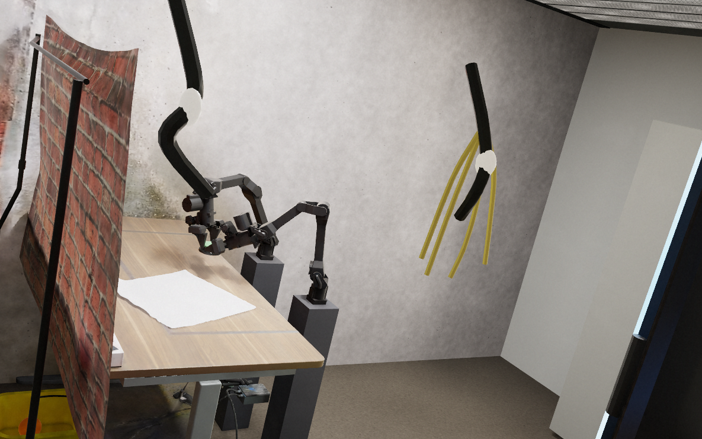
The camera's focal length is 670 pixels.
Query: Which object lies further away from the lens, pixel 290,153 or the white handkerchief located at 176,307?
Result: Pixel 290,153 is deeper.
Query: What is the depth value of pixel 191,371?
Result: Roughly 196 cm from the viewpoint.
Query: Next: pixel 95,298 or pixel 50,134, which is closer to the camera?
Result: Pixel 95,298 is the nearer one.
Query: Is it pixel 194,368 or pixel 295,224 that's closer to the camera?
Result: Pixel 194,368 is closer.
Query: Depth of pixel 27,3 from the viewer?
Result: Maybe 277 cm.
